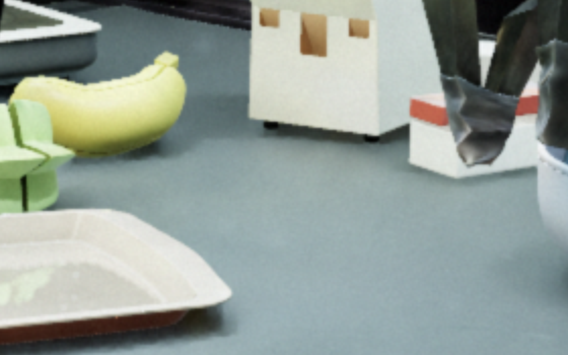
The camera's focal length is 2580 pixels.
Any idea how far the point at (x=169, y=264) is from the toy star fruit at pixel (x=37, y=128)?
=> 0.15 meters
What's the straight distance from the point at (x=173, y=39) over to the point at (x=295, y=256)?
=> roughly 0.49 meters
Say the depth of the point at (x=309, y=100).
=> It's roughly 1.31 meters from the lens.
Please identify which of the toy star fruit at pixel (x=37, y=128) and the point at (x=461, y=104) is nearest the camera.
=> I'd say the point at (x=461, y=104).
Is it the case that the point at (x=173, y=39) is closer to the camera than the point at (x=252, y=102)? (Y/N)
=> N
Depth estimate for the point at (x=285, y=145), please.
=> About 1.30 meters.
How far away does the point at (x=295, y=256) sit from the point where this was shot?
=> Its depth is about 1.09 meters.
